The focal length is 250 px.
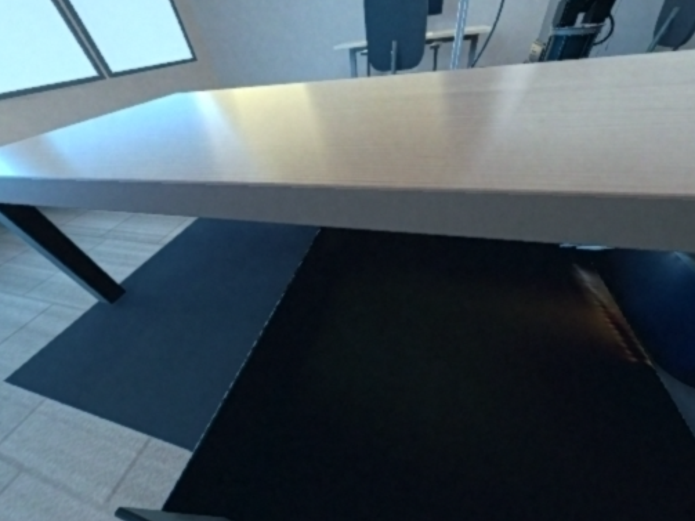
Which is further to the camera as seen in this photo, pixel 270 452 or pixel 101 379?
pixel 101 379

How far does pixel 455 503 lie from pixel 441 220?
0.13 meters

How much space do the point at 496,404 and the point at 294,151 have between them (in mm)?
169

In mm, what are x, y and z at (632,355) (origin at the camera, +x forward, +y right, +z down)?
(152, 173, 58)

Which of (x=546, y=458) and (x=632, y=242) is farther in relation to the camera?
(x=546, y=458)

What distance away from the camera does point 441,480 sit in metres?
0.12

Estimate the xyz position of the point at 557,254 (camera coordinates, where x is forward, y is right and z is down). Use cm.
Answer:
(21.8, 18.2, -0.5)

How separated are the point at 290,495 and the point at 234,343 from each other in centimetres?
10.4

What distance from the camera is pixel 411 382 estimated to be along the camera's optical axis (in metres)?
0.15

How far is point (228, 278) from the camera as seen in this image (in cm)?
24.6

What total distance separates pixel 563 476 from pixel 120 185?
0.24 meters

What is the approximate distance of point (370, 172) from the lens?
8.5 centimetres

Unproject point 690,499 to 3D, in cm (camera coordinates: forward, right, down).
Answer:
(10.8, 14.8, 10.3)

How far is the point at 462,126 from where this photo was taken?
10.8 centimetres

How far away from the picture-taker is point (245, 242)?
28.6 centimetres

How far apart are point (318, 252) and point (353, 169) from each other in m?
0.12

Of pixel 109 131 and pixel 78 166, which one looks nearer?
pixel 78 166

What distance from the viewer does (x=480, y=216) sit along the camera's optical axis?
0.244 feet

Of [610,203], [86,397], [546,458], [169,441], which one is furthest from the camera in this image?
[86,397]

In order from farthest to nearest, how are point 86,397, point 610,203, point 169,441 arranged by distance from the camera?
point 86,397, point 169,441, point 610,203

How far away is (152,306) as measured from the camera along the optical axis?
0.755 feet

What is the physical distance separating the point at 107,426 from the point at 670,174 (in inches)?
50.83

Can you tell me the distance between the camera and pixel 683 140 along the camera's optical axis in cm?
7.7
